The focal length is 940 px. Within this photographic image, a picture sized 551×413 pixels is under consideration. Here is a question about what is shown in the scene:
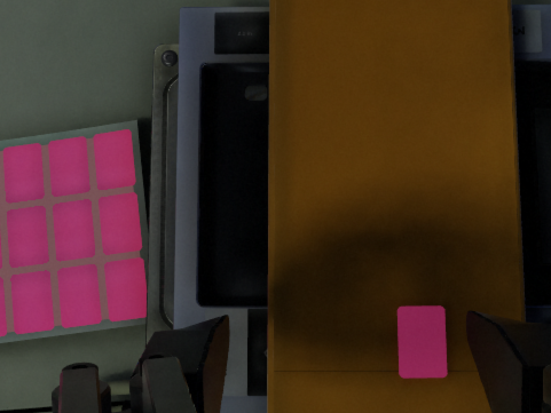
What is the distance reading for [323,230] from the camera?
0.841ft

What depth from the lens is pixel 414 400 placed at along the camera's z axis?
0.815 ft

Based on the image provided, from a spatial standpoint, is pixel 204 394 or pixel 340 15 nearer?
pixel 204 394

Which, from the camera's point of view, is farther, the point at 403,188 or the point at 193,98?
the point at 193,98

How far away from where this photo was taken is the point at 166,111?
0.29 metres

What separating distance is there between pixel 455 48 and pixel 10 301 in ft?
0.52

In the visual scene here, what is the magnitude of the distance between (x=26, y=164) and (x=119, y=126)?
0.03 metres

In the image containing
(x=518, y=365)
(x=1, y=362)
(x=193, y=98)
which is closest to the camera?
(x=518, y=365)

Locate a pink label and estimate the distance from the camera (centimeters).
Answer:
(427, 326), 25.0 centimeters

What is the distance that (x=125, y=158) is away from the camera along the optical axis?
30.3cm

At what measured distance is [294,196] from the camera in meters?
0.26

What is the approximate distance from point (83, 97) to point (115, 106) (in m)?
0.01

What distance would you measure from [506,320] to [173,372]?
0.09 metres

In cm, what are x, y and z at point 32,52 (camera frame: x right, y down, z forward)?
(-8.2, -5.2, 31.7)

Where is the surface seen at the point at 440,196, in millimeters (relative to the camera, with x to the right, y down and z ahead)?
(45, -3, 257)

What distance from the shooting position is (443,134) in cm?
25.9

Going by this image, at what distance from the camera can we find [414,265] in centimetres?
25.4

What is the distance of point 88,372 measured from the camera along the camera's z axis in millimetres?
150
